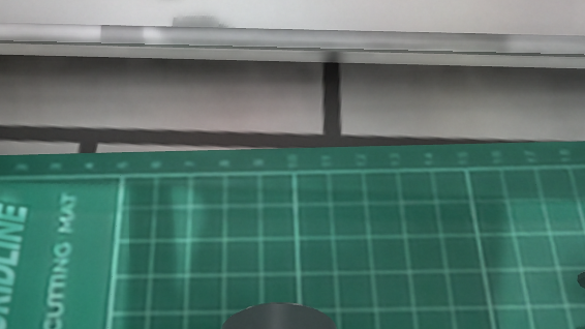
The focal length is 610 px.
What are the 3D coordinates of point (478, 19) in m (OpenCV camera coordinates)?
(0.061, -0.048, 0.208)

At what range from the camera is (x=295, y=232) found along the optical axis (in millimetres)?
172

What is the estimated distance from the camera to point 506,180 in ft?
0.60

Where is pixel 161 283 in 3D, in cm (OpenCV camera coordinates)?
(-3.6, 3.2, 16.4)

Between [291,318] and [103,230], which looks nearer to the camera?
[291,318]

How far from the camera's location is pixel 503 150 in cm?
18.6

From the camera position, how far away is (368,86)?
0.647 feet

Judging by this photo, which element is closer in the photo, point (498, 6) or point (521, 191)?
point (521, 191)

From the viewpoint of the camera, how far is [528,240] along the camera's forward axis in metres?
0.17

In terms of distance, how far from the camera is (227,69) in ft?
0.65

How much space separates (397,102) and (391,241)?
47 millimetres

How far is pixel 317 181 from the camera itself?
179 mm

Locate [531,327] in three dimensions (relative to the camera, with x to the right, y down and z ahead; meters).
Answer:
(0.062, 0.043, 0.163)

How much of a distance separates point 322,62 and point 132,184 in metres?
0.07

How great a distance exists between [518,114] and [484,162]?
23 mm

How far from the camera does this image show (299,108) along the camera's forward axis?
193 mm

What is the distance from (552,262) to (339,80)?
0.08m

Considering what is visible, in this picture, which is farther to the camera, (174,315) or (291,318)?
(174,315)

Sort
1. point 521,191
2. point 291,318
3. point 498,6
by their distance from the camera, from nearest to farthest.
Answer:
point 291,318, point 521,191, point 498,6

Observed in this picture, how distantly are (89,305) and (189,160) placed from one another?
1.96 inches

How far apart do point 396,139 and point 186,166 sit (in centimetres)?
6.4

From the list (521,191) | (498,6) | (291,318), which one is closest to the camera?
(291,318)

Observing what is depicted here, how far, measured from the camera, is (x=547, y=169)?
0.18 m
